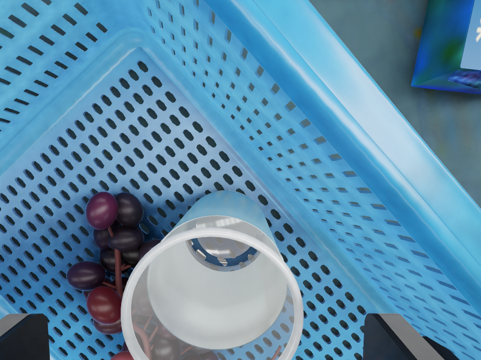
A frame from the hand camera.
### left shift needed to align gripper with the blue basket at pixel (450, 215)? Answer yes or no.
no

### quick check: pixel (184, 98) left or right of the tool tip
left

### Forward distance along the tool axis, fingertips to the dark red grapes (meters)?
roughly 0.094 m

### The dark red grapes are on the left or the right of the end effector?
left

### In the gripper's own coordinates, how far up or down is the blue basket from its approach axis (meters)?
0.030 m up

### Is pixel (437, 28) left or right of the robot hand?
right

### Give the horizontal offset in the image from the fingertips to the clear cup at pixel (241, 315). Answer in meters.
0.009 m right

### What planar nudge makes the fingers point straight at pixel (243, 156) (meters)?
0.010 m right, 0.045 m up

